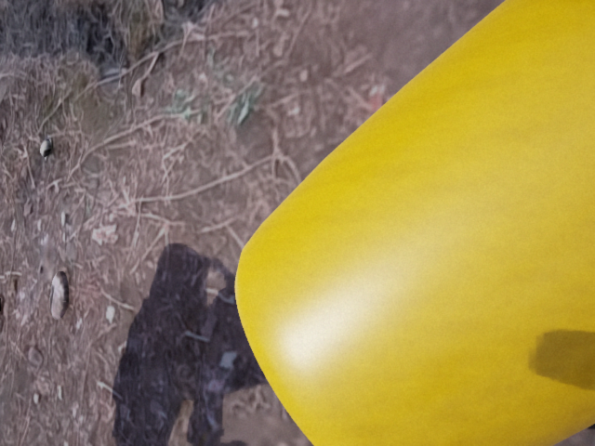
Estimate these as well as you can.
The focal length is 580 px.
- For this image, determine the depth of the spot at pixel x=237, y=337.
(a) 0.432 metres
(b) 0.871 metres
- a
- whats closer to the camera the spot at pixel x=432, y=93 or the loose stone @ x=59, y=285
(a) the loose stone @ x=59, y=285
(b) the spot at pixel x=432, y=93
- b
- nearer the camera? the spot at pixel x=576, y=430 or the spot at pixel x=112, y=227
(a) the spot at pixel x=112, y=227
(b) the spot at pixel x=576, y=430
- b
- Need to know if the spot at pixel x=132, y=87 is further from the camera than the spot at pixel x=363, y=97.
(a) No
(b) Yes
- b
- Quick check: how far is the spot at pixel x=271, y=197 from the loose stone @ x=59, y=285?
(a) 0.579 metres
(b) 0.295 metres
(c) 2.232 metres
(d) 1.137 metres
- b
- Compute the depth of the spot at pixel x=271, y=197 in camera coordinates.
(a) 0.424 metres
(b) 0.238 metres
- a
